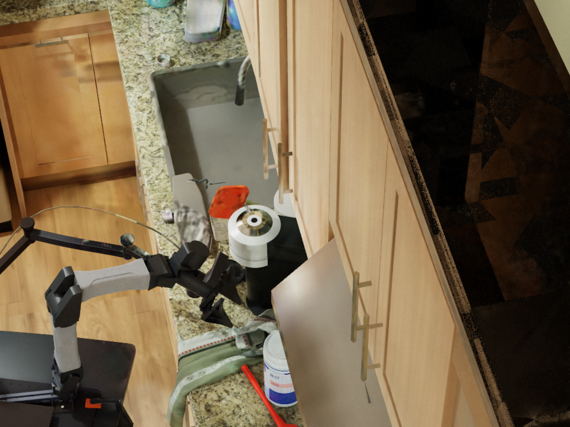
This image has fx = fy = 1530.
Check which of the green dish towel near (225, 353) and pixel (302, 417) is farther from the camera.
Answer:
The green dish towel near (225, 353), it's more distant.
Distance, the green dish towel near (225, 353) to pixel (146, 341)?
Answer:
About 1.12 m.
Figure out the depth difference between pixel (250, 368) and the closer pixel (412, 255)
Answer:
That's about 1.66 m.
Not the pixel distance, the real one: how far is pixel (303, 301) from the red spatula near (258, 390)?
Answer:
About 0.94 m, straight-line.
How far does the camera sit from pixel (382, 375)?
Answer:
Close to 2.87 m.
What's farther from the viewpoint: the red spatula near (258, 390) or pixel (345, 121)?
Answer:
The red spatula near (258, 390) is farther.
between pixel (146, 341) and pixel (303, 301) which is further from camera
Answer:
It would be pixel (146, 341).
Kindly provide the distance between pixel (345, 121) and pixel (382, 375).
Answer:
About 0.48 m, straight-line.
